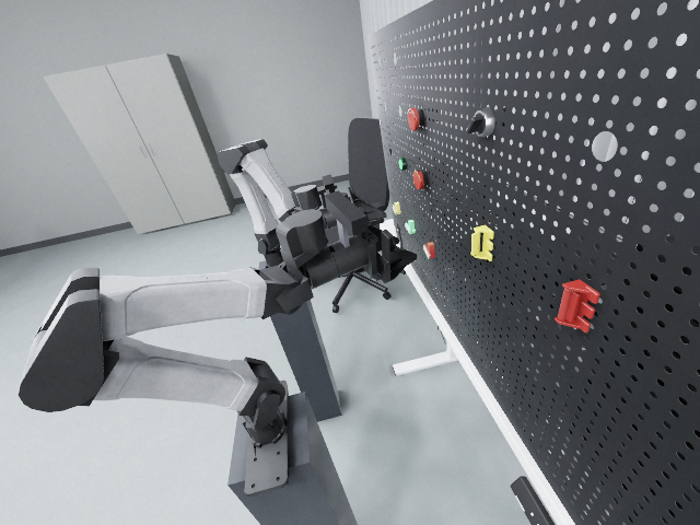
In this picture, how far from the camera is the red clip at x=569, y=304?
0.295m
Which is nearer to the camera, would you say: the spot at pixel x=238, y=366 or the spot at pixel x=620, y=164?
the spot at pixel x=620, y=164
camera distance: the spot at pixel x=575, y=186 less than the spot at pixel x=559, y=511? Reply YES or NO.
YES
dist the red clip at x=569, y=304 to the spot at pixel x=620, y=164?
0.133m
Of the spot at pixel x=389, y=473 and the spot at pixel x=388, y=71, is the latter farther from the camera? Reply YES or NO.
NO
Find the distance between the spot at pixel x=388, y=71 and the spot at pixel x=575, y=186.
0.541m
